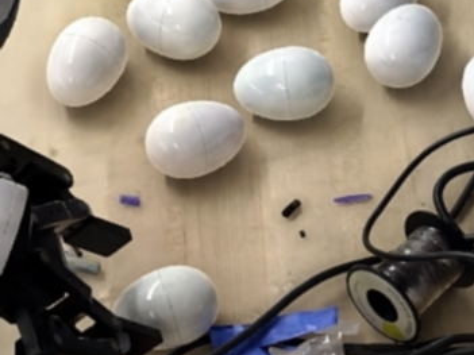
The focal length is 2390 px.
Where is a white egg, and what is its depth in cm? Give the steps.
Location: (407, 49)
Edges: (374, 76), (435, 15)
Span in pixels = sqrt((435 - 374)^2 + (76 - 15)^2) = 86 px
True span ≈ 5.6 cm
Distance from the camera = focal length * true span / span in pixels = 2390 * 5.6 / 86 = 155.6 cm
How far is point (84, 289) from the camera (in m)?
1.27
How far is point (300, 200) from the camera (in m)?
1.44
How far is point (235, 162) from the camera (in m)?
1.46
